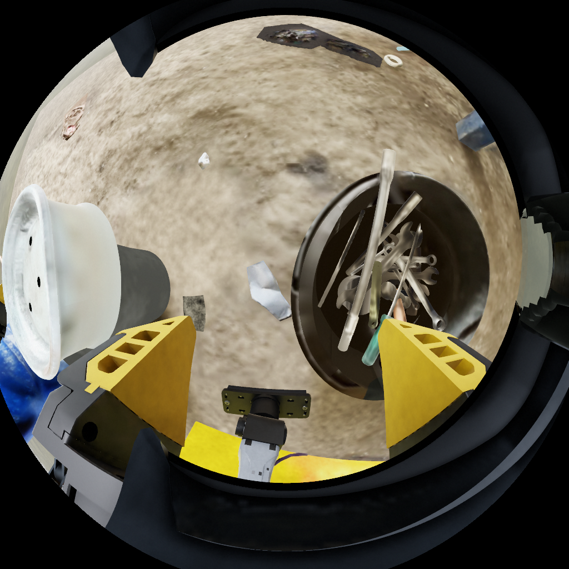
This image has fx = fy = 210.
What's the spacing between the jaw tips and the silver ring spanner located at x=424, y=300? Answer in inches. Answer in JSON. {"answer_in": 12.8}
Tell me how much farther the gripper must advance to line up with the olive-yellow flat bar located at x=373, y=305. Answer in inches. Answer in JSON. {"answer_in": 6.8}
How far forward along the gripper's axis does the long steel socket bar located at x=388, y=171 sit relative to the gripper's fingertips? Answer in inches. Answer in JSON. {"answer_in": 7.1}
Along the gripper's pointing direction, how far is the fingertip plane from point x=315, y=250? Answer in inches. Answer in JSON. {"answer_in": 6.1}
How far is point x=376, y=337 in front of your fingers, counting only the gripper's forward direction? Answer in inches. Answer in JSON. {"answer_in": 5.4}
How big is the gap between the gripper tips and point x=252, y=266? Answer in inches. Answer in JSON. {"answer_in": 12.4}
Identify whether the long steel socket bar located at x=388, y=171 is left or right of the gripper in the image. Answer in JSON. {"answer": "right"}
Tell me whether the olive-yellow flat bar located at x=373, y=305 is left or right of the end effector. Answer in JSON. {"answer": "right"}
